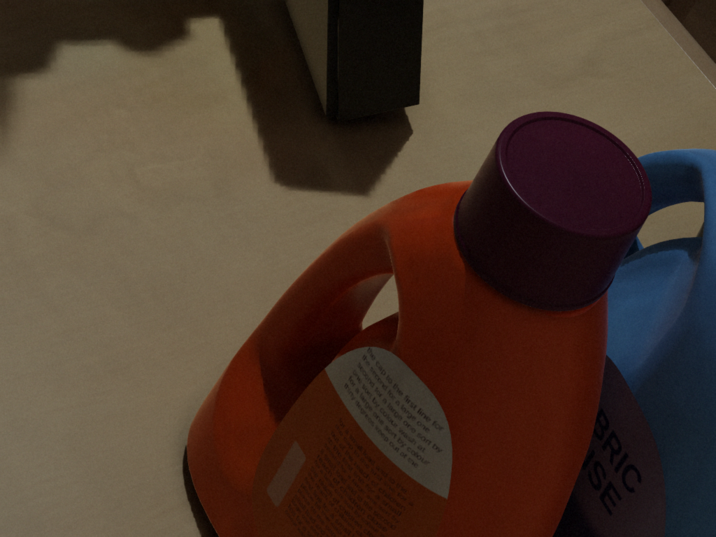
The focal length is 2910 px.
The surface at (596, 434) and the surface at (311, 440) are 0.14 meters apart.
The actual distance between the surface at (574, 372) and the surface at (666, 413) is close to 0.07 meters.
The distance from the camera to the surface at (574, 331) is 1.24 meters.
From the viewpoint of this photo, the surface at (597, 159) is 1.22 meters away.
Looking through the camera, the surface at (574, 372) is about 1.24 meters away.
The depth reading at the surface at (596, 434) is 1.34 meters.
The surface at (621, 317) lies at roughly 1.36 meters from the camera.
